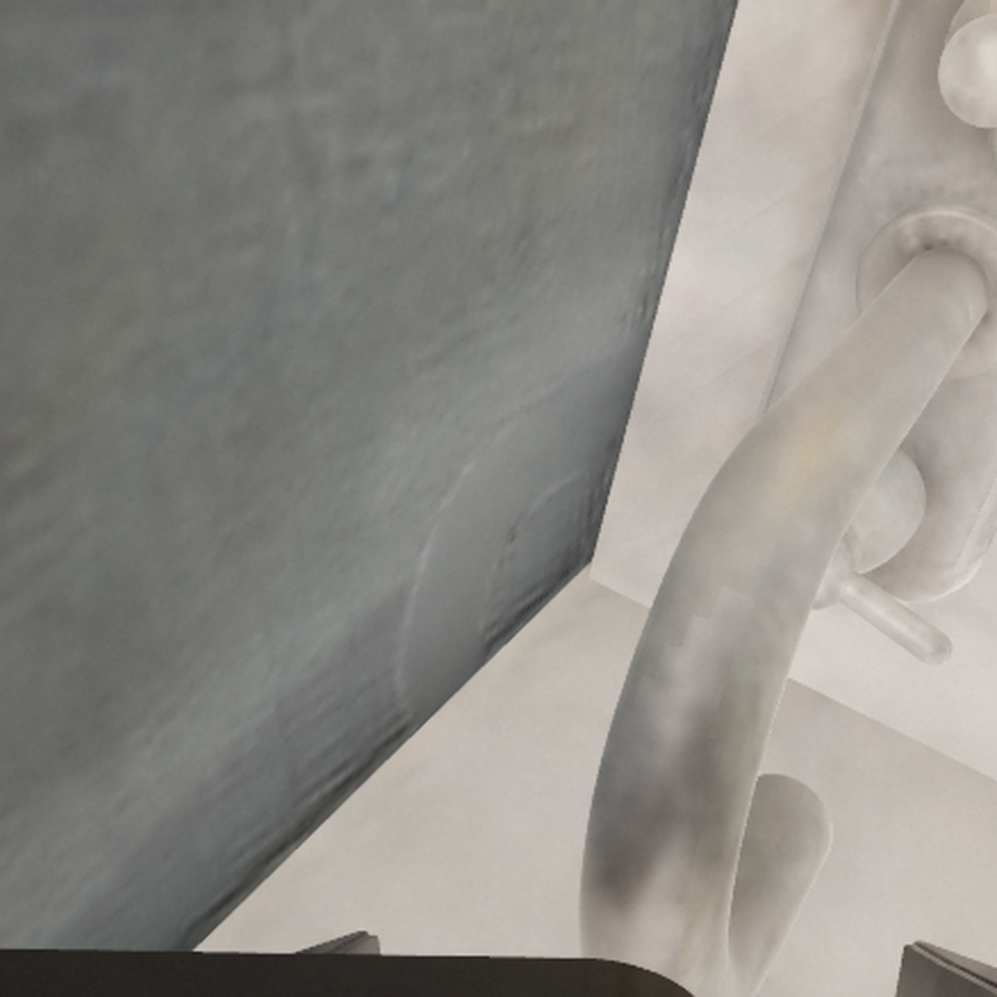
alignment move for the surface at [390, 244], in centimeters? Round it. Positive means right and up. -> -4, +8
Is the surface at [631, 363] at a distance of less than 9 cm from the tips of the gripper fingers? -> No.
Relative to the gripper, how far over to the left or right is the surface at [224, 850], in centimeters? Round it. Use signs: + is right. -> -7
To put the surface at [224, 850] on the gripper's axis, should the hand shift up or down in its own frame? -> down
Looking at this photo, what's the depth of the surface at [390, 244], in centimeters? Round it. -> 17
